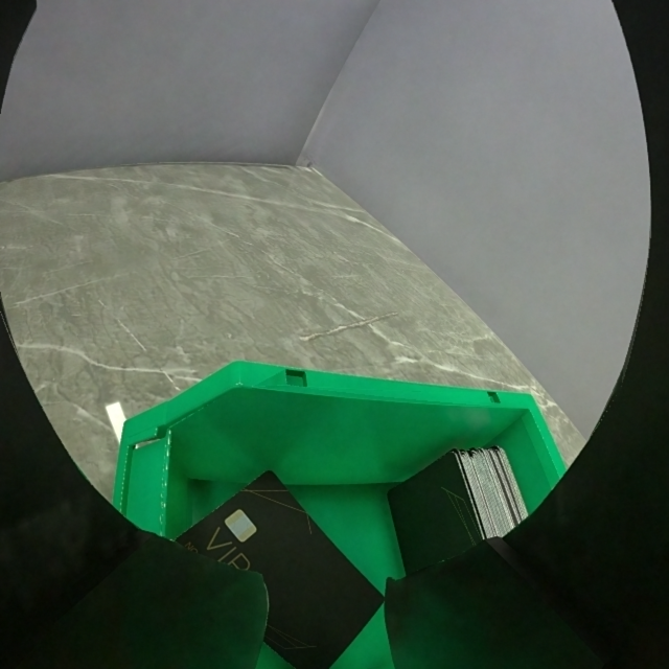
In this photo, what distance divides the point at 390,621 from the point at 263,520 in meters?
0.075

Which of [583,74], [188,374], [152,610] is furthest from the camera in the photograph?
[583,74]

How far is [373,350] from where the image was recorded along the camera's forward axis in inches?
9.98

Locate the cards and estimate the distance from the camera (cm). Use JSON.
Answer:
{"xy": [513, 517], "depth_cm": 12.4}

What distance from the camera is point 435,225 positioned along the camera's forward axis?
376mm

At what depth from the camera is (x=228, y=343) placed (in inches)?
8.05

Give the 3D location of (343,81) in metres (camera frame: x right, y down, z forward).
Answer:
(0.013, -0.362, 0.405)

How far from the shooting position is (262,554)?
117 millimetres

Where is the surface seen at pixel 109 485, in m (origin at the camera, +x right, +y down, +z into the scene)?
(-0.099, 0.067, 0.121)

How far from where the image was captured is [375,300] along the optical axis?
30.0cm

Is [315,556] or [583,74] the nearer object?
[315,556]

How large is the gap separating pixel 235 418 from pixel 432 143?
37.4 centimetres

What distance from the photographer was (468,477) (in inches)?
5.17

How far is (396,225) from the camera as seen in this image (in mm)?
414

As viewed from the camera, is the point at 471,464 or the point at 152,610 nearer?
the point at 152,610

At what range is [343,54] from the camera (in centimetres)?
37.9

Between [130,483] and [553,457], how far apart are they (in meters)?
0.172

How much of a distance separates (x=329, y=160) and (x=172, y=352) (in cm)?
39.5
